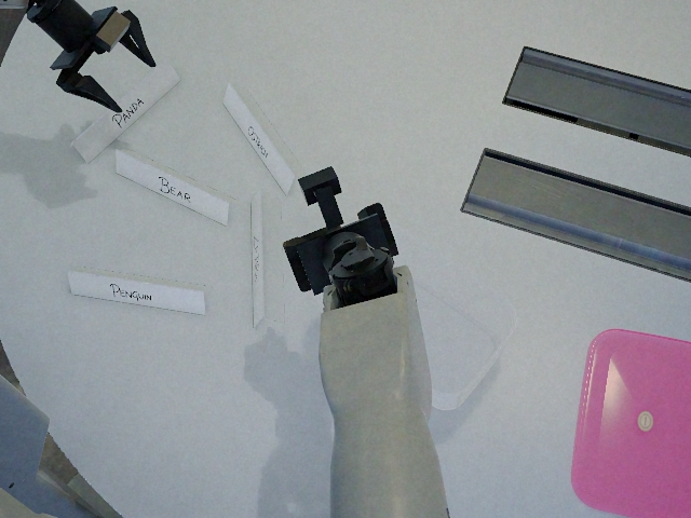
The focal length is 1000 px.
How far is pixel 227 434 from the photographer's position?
4.362 ft

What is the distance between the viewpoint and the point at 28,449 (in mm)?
1161

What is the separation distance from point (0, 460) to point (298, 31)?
83.0cm

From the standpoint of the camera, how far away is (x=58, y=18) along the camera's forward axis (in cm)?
126.8

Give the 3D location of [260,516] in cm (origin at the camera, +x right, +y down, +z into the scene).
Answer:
(-10.9, 33.0, 128.0)

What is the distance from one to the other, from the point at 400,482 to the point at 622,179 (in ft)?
2.524

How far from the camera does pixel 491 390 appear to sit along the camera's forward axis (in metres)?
1.332

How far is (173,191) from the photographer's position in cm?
148.0

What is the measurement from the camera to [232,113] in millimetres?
1545

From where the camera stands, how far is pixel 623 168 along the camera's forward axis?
4.800 ft

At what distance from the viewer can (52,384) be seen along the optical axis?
137.7 cm

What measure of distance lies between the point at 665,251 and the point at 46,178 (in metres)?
0.919

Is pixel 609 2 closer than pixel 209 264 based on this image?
No

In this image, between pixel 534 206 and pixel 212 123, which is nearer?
pixel 534 206

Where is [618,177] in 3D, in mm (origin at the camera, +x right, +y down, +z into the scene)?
(398, -119, 1458)

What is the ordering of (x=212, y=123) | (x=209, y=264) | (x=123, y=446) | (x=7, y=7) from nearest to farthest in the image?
(x=7, y=7)
(x=123, y=446)
(x=209, y=264)
(x=212, y=123)

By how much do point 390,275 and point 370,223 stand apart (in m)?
0.146

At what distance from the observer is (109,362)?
138.6cm

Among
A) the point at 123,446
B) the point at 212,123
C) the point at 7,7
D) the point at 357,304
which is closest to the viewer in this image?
the point at 357,304

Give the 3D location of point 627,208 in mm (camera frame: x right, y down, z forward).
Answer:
(405, -72, 1434)

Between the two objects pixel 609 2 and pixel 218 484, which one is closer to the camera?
pixel 218 484

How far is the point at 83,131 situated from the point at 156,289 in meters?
0.324

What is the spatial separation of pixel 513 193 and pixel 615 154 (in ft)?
0.544
